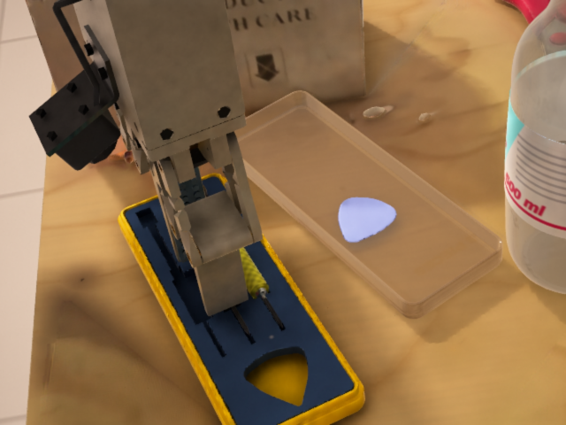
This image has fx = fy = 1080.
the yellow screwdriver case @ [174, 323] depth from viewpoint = 20 inches
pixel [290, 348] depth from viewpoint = 19 inches
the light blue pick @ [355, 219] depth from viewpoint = 22 inches
